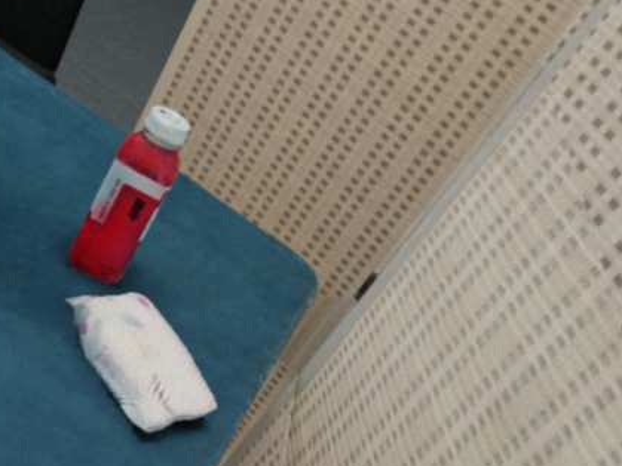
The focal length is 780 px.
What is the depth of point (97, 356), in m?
0.701
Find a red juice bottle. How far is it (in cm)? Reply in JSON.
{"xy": [118, 202], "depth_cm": 75.1}
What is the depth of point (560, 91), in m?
0.682
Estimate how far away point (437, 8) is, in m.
1.184
